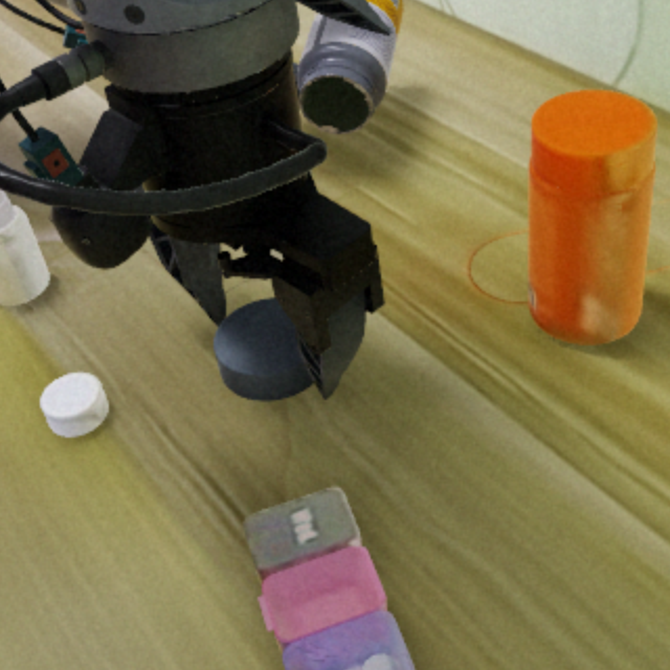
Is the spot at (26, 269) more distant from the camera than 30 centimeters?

Yep.

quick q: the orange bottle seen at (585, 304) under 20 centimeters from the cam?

Nope.

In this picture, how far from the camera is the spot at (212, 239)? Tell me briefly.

The camera is 38.2 centimeters from the spot at (212, 239).

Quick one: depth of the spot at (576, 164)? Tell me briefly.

Approximately 39.0 centimeters.

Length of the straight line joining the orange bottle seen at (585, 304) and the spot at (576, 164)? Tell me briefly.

It's about 7.4 centimeters.

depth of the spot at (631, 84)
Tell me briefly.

About 60.2 centimeters from the camera.

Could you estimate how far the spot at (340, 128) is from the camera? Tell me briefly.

Its depth is about 55.8 centimeters.

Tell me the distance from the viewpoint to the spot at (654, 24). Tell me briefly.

Estimated at 55.9 centimeters.

